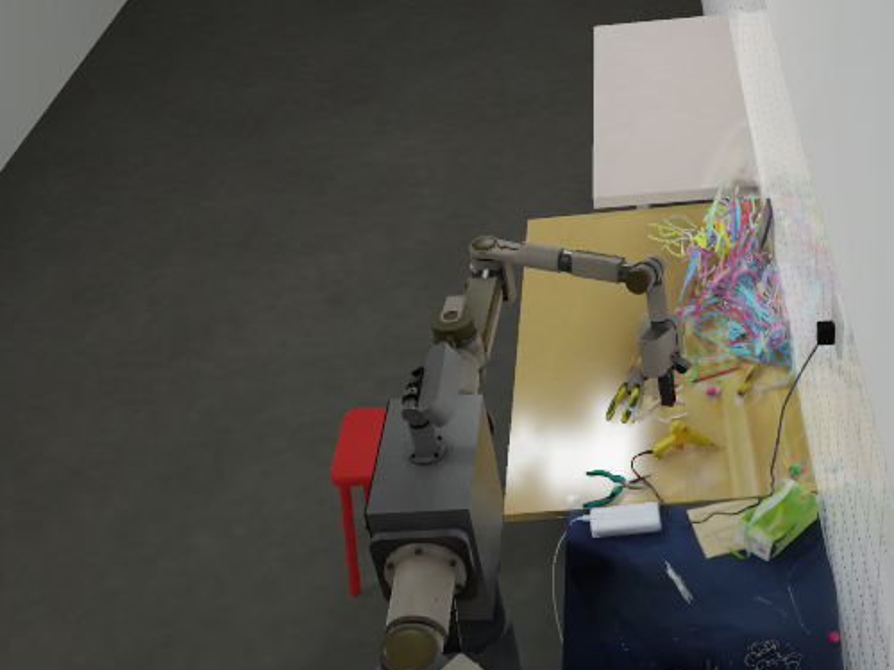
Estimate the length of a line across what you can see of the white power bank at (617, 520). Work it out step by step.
True size ≈ 15.2 cm
Edges: (590, 523), (659, 516)
Size in pixels = √((659 - 590)² + (523 - 516)²) = 69 px
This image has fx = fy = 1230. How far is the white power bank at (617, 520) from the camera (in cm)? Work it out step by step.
Distance from the camera = focal length × true size / size in pixels = 1230 × 15.2 / 69 = 271.0 cm
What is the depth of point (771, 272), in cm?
326.4
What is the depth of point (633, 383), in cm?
303.7
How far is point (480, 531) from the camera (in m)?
1.99
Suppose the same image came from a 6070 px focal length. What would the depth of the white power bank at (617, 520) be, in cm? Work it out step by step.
Distance from the camera = focal length × true size / size in pixels = 6070 × 15.2 / 69 = 1337.2 cm
